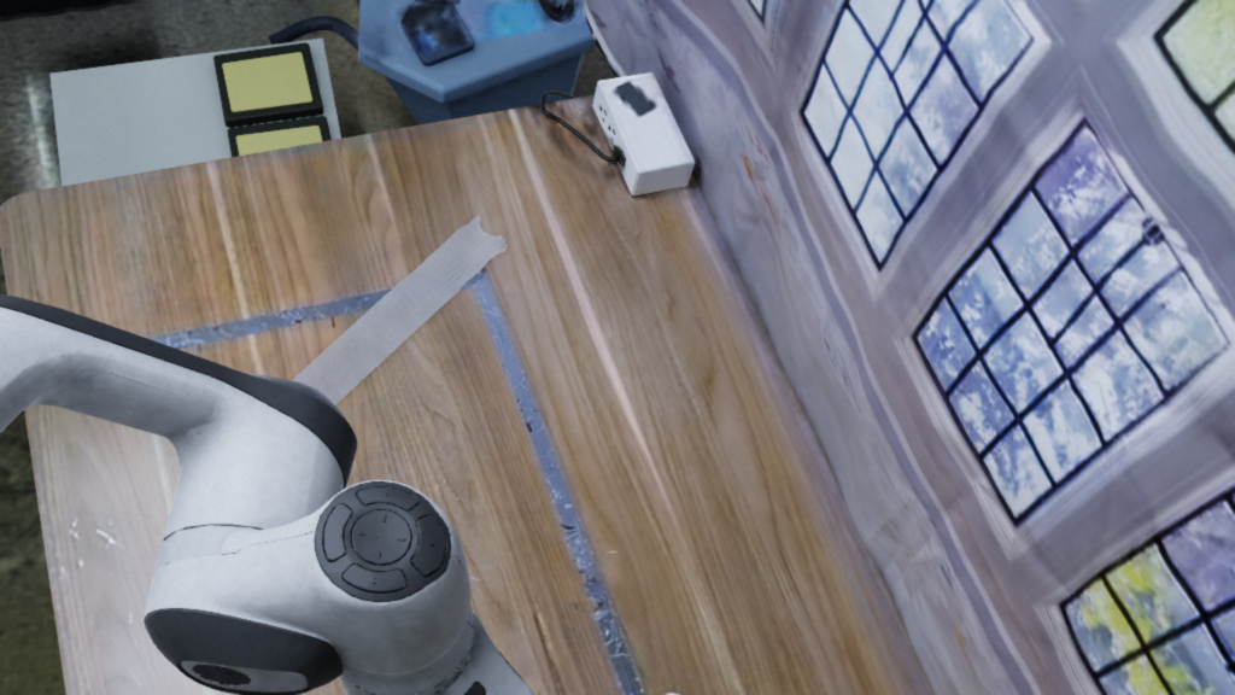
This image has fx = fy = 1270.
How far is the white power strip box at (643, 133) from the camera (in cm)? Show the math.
Real span ≈ 14.7 cm
Endpoints: (618, 77), (668, 190)
Span in pixels = √((668 - 618)² + (190 - 77)²) = 124 px
Depth = focal length × real span / span in pixels = 1270 × 14.7 / 124 = 150.6 cm
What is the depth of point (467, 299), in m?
1.34
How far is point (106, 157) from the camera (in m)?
2.05
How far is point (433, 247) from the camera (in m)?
1.37
